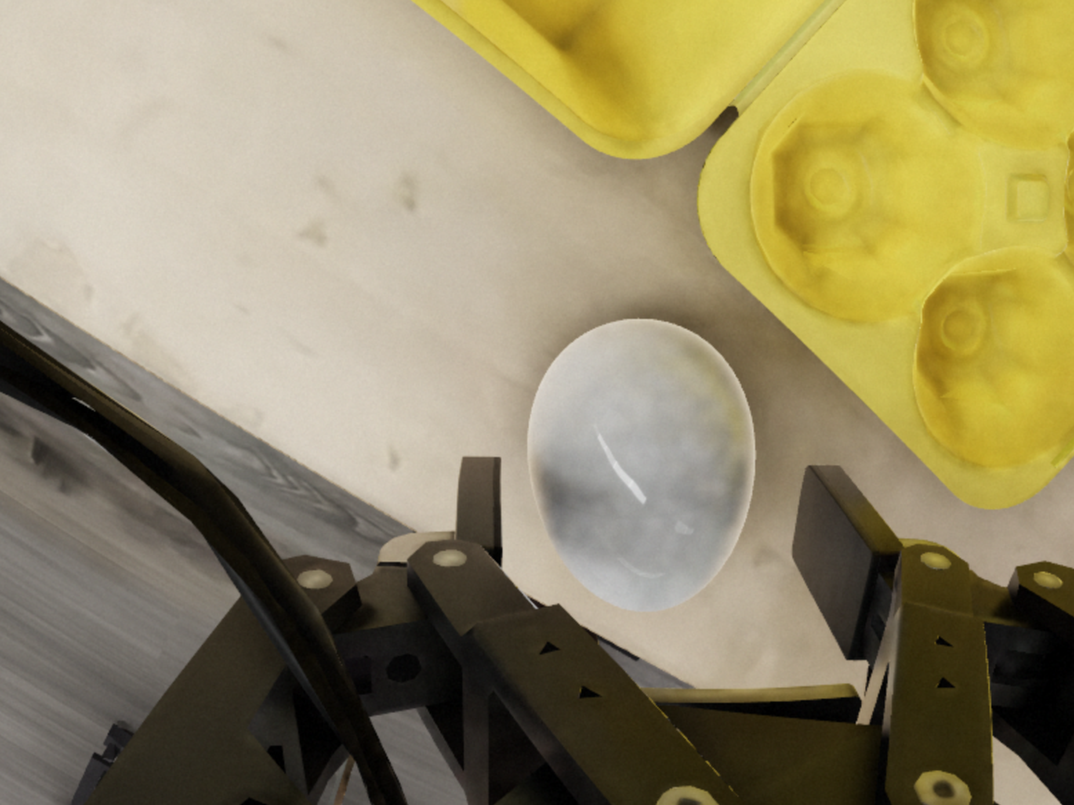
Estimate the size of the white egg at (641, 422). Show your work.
Actual span ~ 5.7 cm
Edges: (641, 319), (641, 611)
Span in pixels = 611 - 319 = 292 px
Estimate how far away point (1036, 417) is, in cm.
17.0
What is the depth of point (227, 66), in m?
0.16
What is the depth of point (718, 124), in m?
0.17
